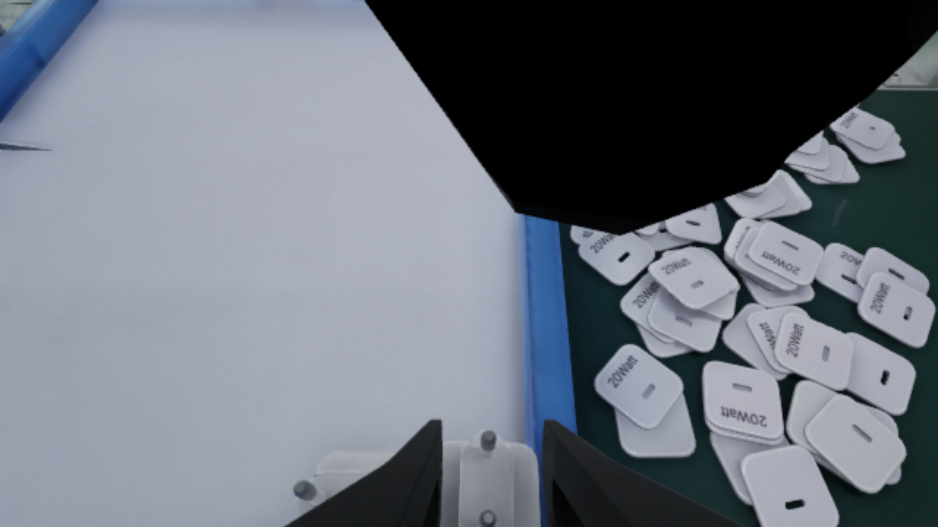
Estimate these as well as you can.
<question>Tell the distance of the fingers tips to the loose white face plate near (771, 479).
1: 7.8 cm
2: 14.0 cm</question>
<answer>2</answer>
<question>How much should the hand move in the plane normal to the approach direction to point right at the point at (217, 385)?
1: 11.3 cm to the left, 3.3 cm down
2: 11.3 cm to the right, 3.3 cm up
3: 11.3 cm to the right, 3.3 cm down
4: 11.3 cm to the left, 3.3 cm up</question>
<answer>1</answer>
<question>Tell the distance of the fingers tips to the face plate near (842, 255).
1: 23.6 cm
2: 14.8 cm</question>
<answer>1</answer>
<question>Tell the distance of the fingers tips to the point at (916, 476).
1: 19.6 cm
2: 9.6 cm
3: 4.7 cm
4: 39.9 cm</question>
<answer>1</answer>
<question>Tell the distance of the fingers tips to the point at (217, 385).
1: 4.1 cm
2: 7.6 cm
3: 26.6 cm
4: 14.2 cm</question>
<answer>4</answer>
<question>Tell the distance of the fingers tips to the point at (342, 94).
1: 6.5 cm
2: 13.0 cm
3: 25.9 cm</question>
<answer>3</answer>
